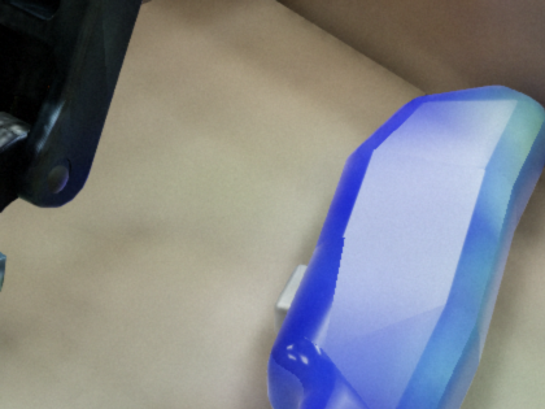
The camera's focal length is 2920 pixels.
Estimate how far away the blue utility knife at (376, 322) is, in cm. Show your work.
Physical size ~ 3.9 cm
Edges: (282, 288), (479, 361)
Size in pixels = sqrt((479 - 282)**2 + (361 - 288)**2) = 210 px
Distance from the camera = focal length * physical size / size in pixels = 2920 * 3.9 / 210 = 54.2 cm
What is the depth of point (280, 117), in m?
0.603
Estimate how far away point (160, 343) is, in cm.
54.2
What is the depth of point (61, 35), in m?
0.459
